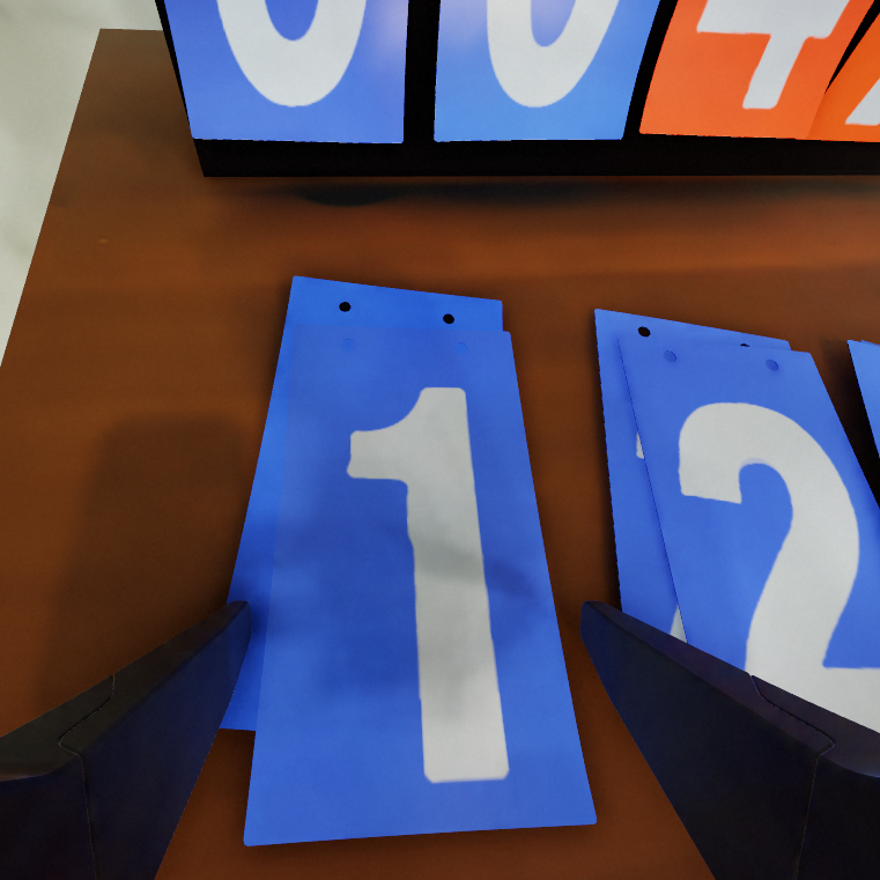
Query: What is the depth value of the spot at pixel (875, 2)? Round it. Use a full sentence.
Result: The estimated depth of the spot at pixel (875, 2) from the camera is 16 centimetres.
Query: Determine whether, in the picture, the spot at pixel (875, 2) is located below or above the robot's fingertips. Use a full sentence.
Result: In the picture, the spot at pixel (875, 2) is above the robot's fingertips.
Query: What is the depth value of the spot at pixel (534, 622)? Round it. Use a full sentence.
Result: The estimated depth of the spot at pixel (534, 622) from the camera is 11 centimetres.
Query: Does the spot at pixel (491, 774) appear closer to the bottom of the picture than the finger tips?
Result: Yes.
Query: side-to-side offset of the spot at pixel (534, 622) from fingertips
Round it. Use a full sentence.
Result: The lateral offset of the spot at pixel (534, 622) from the gripper fingertips is 3 centimetres right.
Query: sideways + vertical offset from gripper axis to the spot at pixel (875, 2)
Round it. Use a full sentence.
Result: You point straight at the spot at pixel (875, 2) after moving 19 centimetres right and 21 centimetres up.
